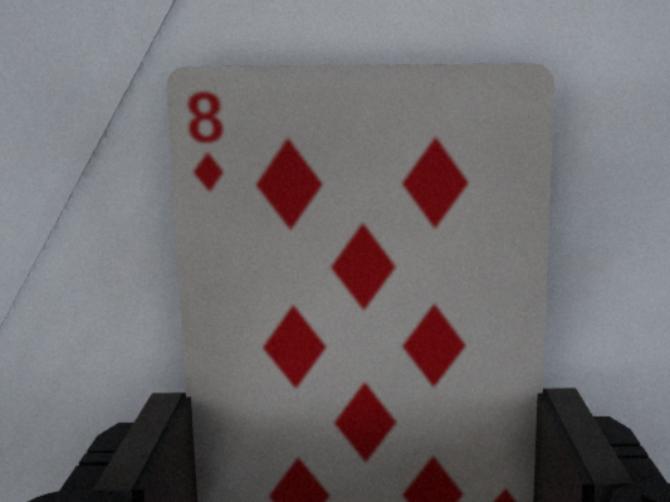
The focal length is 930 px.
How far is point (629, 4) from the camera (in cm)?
16.2
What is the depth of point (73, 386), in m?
0.175
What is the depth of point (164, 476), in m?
0.129
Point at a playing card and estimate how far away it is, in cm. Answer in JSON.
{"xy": [351, 293], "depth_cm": 14.4}
